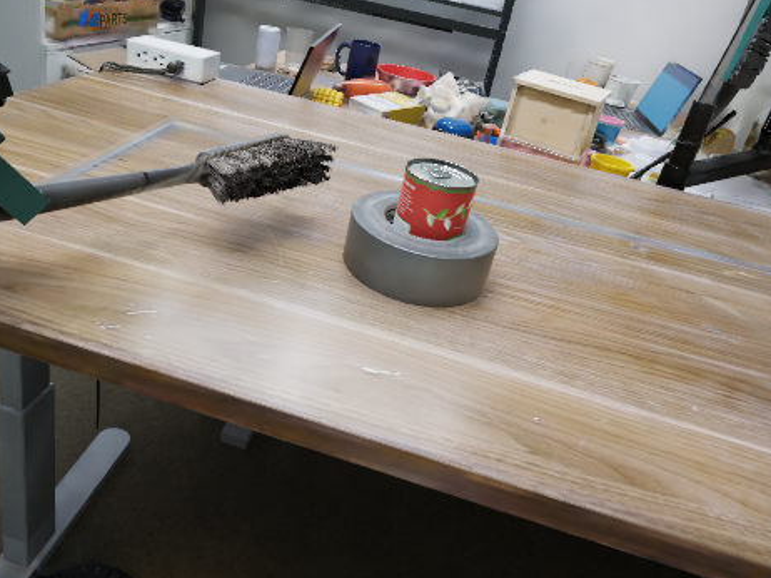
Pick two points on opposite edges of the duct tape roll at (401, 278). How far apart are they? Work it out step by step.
Physical size: about 13.3 cm
Opposite edges: (347, 232), (490, 271)
Size in the image = sqrt((490 - 347)^2 + (271 - 232)^2) = 148 px
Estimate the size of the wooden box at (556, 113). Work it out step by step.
Physical size: about 15.5 cm
Opposite edges: (509, 101), (597, 124)
Size in the image = sqrt((597 - 509)^2 + (124 - 101)^2) = 91 px
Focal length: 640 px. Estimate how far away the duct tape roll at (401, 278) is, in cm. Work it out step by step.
Depth = focal length * physical size / size in the image = 640 * 13.3 / 148 = 57.5 cm
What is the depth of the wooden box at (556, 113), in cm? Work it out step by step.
Depth = focal length * physical size / size in the image = 640 * 15.5 / 91 = 109.0 cm
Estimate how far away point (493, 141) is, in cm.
131.5
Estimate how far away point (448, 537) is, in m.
1.391
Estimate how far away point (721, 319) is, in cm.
63.9
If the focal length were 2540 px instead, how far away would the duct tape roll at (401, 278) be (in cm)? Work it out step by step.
Depth = focal length * physical size / size in the image = 2540 * 13.3 / 148 = 228.3 cm
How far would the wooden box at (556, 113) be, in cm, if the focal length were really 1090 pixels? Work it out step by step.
Depth = focal length * physical size / size in the image = 1090 * 15.5 / 91 = 185.7 cm
